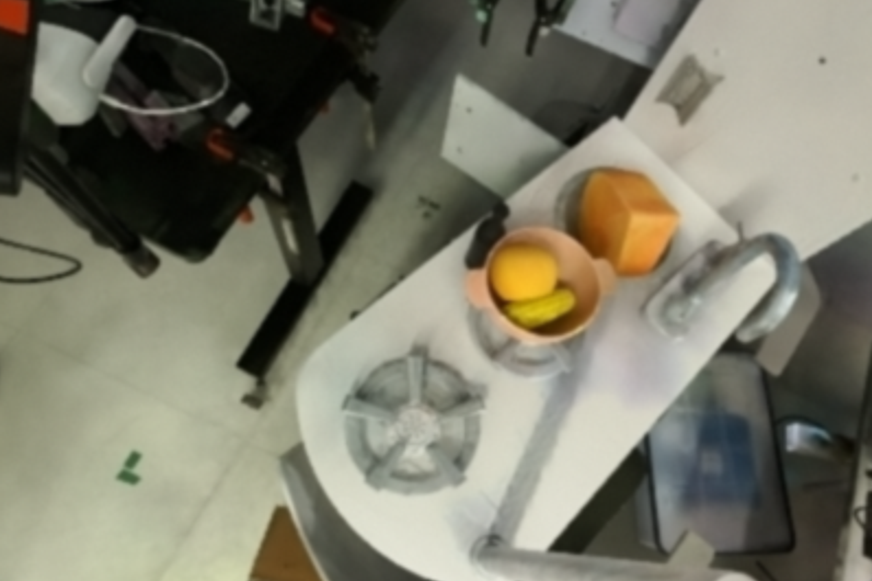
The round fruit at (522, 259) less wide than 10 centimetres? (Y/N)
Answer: Y
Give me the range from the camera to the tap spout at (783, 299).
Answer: Estimated at 49.3 centimetres.
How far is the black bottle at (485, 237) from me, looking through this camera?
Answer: It's 53.8 centimetres away.
